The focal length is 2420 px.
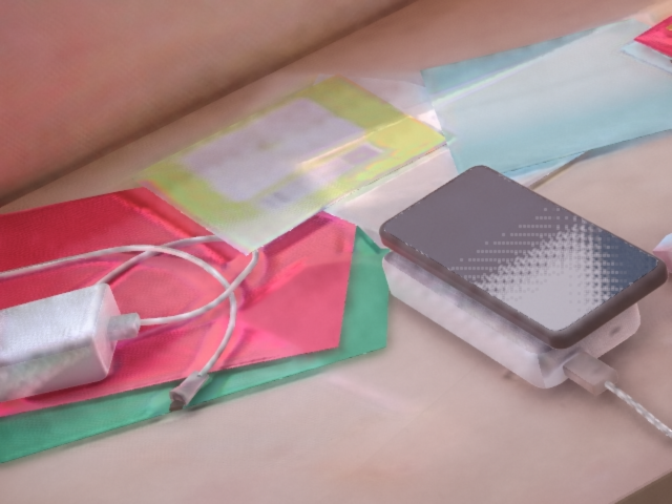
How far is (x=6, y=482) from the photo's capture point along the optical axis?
1.328 m

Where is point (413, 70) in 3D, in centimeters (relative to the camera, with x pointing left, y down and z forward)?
(-5.0, -11.7, 156.8)

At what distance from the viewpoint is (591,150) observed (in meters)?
1.432

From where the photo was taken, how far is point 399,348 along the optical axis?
132.7 centimetres

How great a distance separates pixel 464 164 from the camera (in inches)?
56.85

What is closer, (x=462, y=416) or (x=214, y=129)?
(x=462, y=416)

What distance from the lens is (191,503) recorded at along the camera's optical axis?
1267 mm

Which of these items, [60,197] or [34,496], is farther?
[60,197]

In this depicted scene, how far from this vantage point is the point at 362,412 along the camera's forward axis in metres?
1.289

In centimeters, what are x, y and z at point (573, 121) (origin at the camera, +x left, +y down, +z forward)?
(-14.3, -7.9, 145.6)

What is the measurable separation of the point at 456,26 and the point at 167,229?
254 millimetres

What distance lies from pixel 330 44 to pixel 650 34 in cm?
23.6

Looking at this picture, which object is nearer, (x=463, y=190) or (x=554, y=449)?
(x=554, y=449)

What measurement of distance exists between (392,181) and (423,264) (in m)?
0.146

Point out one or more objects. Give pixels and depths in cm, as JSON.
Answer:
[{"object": "light blue paper sheet", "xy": [517, 118], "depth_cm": 147.5}, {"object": "light green bordered paper sheet", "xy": [316, 159], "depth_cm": 149.4}, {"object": "white charger", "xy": [45, 359], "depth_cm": 136.3}, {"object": "white usb cable", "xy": [597, 372], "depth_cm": 123.3}, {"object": "smartphone", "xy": [470, 222], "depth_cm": 133.1}]

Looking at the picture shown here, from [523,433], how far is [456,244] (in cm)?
13.0

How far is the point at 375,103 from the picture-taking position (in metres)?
1.537

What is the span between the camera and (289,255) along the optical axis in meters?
1.422
